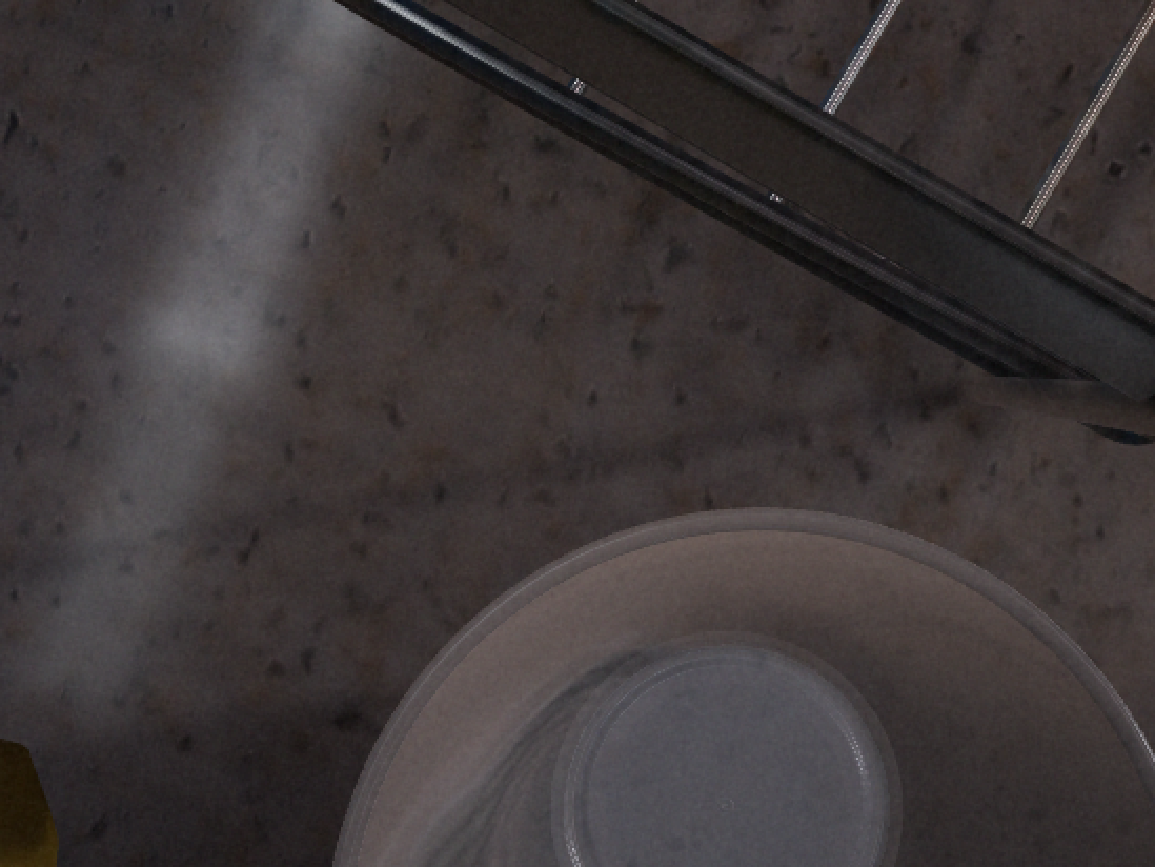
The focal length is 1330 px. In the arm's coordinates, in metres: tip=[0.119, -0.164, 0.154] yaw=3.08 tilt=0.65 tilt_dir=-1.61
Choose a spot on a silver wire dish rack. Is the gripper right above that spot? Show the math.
Silver wire dish rack: at (970, 255)
Spot straight below the gripper: (667, 711)
Error right in the picture ≈ 0.020 m
Error up in the picture ≈ 0.037 m
Picture right, in the arm's axes = (cos(yaw), sin(yaw)) = (cos(3.08), sin(3.08)) = (-0.998, 0.062)
Picture up, in the arm's axes = (-sin(yaw), cos(yaw)) = (-0.062, -0.998)
Move = error right * picture right + error up * picture up = 0.020 * (-0.998, 0.062) + 0.037 * (-0.062, -0.998) = (-0.022, -0.036) m
Target = tip + move = (0.119, -0.164) + (-0.022, -0.036) = (0.097, -0.200) m
Distance to move = sqrt((-0.022)^2 + (-0.036)^2) = 0.042 m
Lined up (within 0.02 m)? 0.042 >= 0.02, so no
